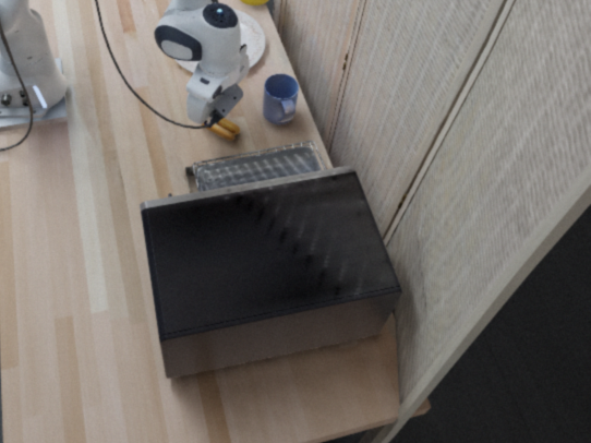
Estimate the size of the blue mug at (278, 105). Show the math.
True size ≈ 12.1 cm
Opposite edges: (277, 124), (282, 74)
Size in pixels = √((282 − 277)² + (124 − 74)²) = 50 px
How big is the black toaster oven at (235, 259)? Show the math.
True size ≈ 41.1 cm
Opposite edges: (150, 277), (379, 229)
Size in pixels = √((379 − 150)² + (277 − 229)²) = 234 px
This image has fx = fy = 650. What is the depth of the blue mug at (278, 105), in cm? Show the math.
Distance = focal length × true size ÷ size in pixels = 650 × 12.1 ÷ 50 = 157.3 cm
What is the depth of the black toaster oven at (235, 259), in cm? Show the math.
Distance = focal length × true size ÷ size in pixels = 650 × 41.1 ÷ 234 = 114.2 cm
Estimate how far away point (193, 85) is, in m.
1.381
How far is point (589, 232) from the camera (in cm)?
234.5
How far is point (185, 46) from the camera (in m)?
1.319
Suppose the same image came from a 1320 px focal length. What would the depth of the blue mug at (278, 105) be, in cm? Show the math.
Distance = focal length × true size ÷ size in pixels = 1320 × 12.1 ÷ 50 = 319.4 cm
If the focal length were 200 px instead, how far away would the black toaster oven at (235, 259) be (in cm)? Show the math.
Distance = focal length × true size ÷ size in pixels = 200 × 41.1 ÷ 234 = 35.1 cm
